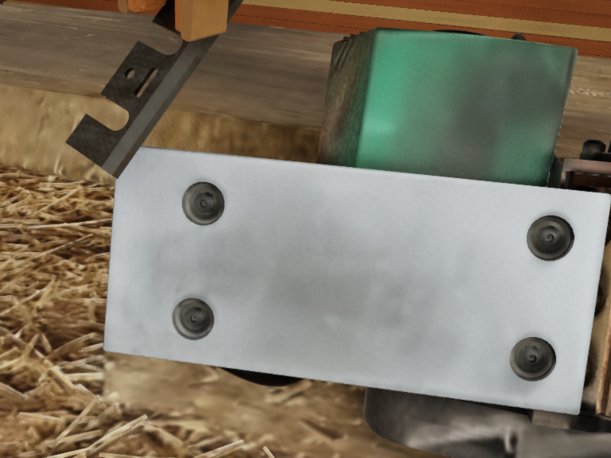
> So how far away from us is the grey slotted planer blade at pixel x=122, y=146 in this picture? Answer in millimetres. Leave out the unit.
199
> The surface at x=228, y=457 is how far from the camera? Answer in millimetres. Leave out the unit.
293
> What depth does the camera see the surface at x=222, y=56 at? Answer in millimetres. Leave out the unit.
496
